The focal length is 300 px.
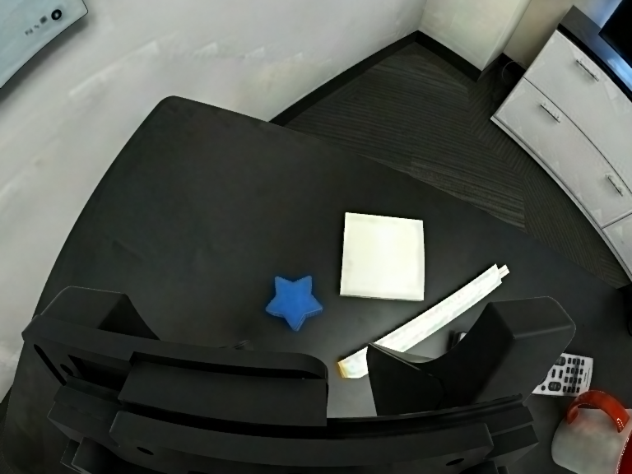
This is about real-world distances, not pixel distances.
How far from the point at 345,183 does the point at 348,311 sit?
0.420ft

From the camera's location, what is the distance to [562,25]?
0.705 m

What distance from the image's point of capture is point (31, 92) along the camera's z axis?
15.21 inches

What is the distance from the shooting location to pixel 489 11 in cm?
106.8

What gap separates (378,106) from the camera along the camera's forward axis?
1.386m

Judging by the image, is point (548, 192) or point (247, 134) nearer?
point (247, 134)

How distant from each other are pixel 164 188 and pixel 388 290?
0.838 feet

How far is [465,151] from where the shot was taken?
1317 mm

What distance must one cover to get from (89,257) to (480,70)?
1.961 meters

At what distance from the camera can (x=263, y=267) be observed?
0.272 meters

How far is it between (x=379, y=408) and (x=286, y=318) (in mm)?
113

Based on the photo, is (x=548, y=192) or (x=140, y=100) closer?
(x=140, y=100)

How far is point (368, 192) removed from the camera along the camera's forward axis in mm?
300

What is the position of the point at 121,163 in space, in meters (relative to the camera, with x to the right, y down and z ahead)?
(-0.242, -0.091, 0.310)

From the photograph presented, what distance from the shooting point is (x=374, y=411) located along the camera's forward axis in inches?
9.08

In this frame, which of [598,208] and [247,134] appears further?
[598,208]

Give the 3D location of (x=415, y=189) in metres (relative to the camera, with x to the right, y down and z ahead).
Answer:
(0.105, -0.050, 0.303)
